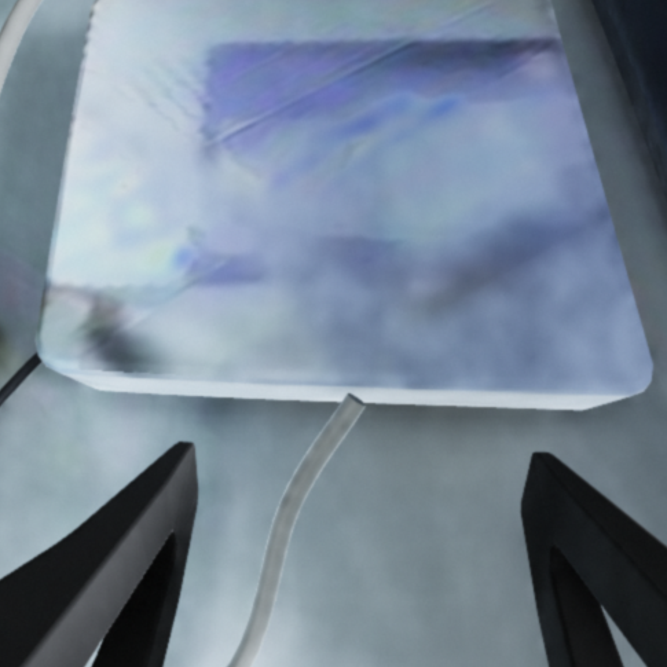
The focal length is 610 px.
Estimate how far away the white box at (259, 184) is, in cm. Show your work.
Real size ≈ 13.9 cm
Edge pixels: (60, 178), (604, 197)
Size in the image = √((604 − 60)² + (197 − 178)²) = 544 px
Distance from the camera = focal length × real size ÷ size in the image = 610 × 13.9 ÷ 544 = 15.6 cm
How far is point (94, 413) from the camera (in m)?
0.171
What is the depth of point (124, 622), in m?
0.092
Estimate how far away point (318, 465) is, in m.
0.137
